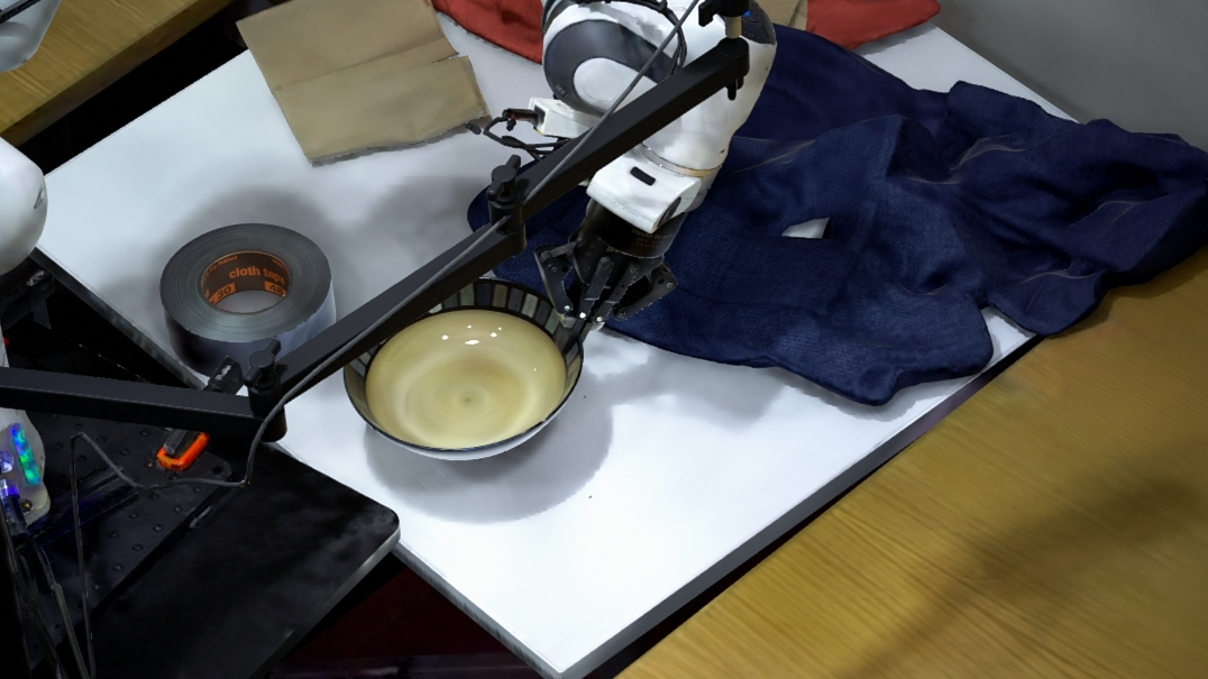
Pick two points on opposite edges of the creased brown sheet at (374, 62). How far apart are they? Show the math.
Real span ≈ 17.0 cm
Edge pixels: (277, 102), (445, 35)
Span in pixels = √((445 - 277)² + (102 - 35)²) = 181 px
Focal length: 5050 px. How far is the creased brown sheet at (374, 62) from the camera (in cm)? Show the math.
Distance from the camera = focal length × real span / span in pixels = 5050 × 17.0 / 181 = 474.3 cm
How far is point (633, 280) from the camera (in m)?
4.161
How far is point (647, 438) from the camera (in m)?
4.235
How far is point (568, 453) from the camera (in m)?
4.228
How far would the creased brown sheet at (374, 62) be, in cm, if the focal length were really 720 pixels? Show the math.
Distance from the camera = focal length × real span / span in pixels = 720 × 17.0 / 181 = 67.6 cm
